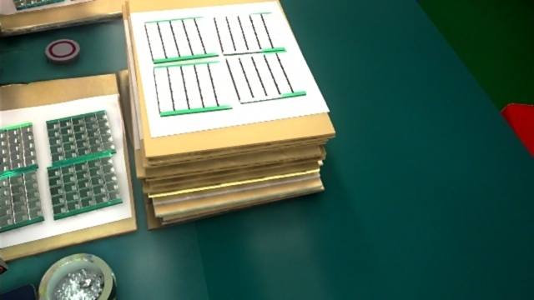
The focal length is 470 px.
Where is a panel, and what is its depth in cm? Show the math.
Pixel: (56, 188)
Opposite edges: (50, 194), (115, 178)
Span in the image = sqrt((115 - 50)^2 + (194 - 178)^2) = 67 px
Real span: about 10.2 cm
Depth = focal length * real span / span in the image = 470 * 10.2 / 67 = 71.6 cm
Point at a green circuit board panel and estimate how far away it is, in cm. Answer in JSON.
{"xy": [70, 156], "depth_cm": 79.0}
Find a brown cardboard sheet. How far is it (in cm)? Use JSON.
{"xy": [57, 89], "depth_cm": 89.1}
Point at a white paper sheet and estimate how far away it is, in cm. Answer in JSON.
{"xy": [113, 120], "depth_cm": 85.6}
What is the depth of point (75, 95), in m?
0.887
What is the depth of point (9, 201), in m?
0.728
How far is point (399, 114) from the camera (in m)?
0.946
